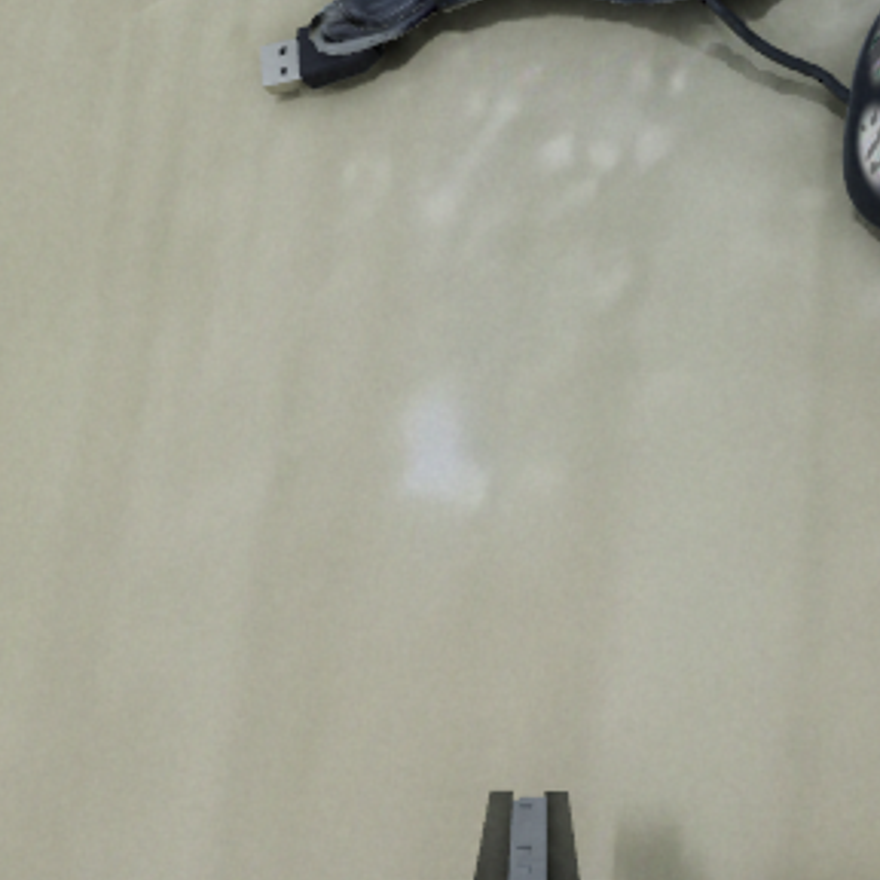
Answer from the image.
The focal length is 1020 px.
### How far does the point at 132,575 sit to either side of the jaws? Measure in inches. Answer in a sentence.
The lateral offset of the point at 132,575 from the gripper fingertips is 4.1 in to the left.

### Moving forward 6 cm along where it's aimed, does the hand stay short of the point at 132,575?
yes

